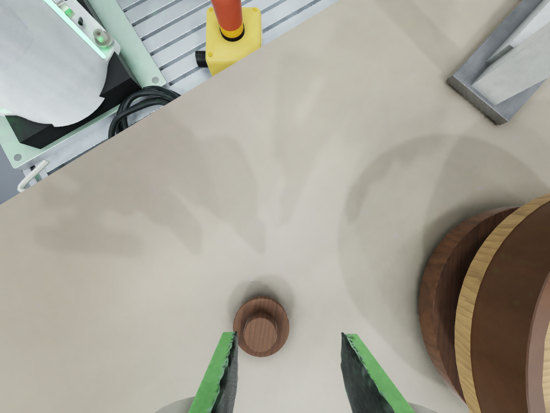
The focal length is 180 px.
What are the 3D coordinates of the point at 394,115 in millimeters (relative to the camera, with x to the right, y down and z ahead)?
(99, -75, 149)

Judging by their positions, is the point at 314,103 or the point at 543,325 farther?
the point at 314,103

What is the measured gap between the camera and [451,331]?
0.388 feet

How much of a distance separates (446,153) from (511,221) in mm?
73

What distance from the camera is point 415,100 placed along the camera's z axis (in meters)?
0.15

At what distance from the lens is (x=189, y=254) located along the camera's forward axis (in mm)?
141

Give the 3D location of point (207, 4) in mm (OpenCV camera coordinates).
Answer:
(-113, -336, 301)

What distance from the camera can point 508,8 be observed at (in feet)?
0.51

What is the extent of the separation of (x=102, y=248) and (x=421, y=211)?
0.831 ft

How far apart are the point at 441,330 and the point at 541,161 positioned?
6.29 inches

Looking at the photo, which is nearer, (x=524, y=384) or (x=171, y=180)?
(x=524, y=384)

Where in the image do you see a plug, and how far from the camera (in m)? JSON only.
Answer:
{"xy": [254, 331], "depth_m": 0.117}

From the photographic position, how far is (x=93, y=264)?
0.461 ft

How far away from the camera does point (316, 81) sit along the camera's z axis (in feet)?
0.50

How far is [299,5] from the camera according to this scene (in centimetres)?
29.8

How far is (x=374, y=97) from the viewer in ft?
0.49

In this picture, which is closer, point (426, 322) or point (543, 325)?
point (543, 325)

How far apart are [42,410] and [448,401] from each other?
29.8 centimetres
